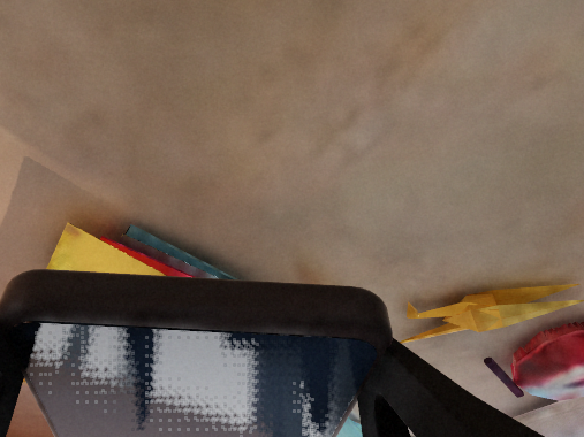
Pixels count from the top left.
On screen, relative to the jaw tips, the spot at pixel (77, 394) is lower.
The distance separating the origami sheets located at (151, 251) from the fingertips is 12.4 centimeters.
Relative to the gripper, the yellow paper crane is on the right.
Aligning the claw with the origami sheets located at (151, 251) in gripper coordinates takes 2.9 centimeters to the left and 4.7 centimeters down.
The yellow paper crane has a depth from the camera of 26.1 centimeters.
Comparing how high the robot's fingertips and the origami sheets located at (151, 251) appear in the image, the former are lower.
